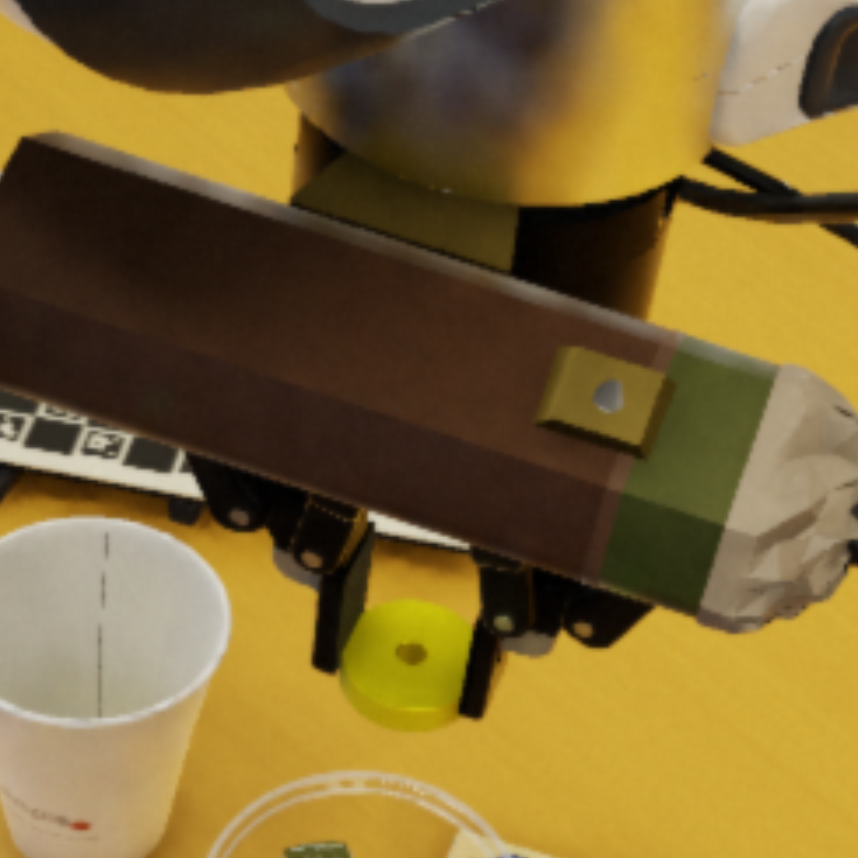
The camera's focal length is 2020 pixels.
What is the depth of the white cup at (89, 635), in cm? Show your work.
Actual span ≈ 11.7 cm
Opposite edges: (48, 522), (162, 833)
Span in the image = √((162 − 48)² + (833 − 522)²) = 331 px
Depth = focal length × actual span ÷ span in the image = 2020 × 11.7 ÷ 331 = 71.4 cm
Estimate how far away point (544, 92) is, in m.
0.333
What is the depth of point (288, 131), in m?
1.026
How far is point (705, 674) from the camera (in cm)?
82.9
